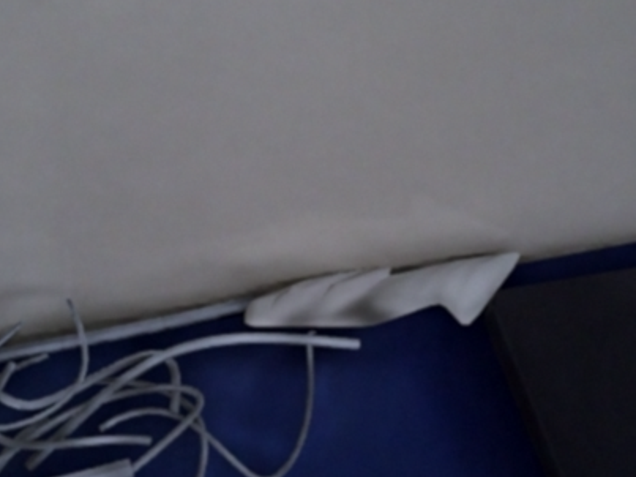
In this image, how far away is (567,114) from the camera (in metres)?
0.36

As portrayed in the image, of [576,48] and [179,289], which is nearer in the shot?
[576,48]

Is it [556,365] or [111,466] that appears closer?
[111,466]

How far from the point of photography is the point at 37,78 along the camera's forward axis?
0.28m

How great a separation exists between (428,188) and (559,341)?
76 mm

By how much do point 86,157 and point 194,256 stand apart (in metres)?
0.07

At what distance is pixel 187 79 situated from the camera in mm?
299

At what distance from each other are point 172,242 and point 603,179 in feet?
0.52

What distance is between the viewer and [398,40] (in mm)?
308

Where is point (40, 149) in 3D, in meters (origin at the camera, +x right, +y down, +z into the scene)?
(-0.078, -0.025, 0.306)

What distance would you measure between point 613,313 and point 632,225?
4.7cm

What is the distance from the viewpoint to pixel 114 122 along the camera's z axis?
1.001ft

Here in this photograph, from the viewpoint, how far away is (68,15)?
272mm

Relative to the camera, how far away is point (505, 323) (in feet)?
1.27

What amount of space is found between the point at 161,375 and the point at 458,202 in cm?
12.1

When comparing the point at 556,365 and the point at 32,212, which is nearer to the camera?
the point at 32,212

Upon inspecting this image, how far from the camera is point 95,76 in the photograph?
0.29m

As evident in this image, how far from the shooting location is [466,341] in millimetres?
397

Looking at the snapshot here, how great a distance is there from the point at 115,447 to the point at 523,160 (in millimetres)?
170

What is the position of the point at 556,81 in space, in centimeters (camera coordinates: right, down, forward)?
(7.6, -5.0, 34.1)

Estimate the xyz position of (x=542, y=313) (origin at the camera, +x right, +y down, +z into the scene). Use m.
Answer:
(0.083, 0.028, 0.391)
